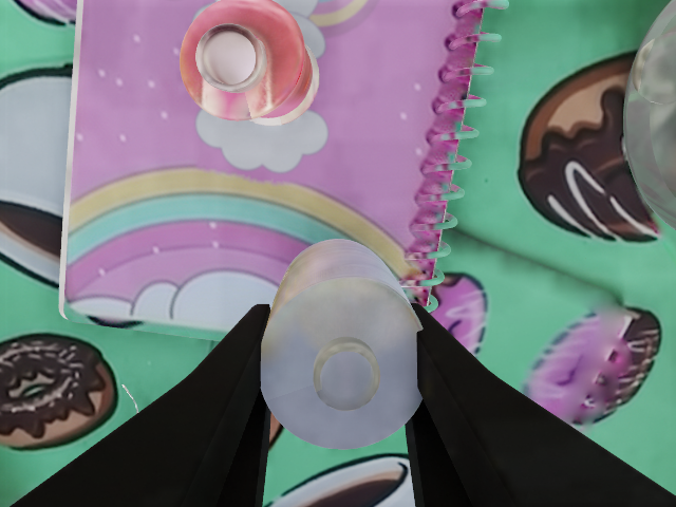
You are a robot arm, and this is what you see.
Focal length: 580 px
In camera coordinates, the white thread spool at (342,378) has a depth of ten centimetres.
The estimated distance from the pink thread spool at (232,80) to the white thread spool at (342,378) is six centimetres.
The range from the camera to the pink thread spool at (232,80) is eleven centimetres.
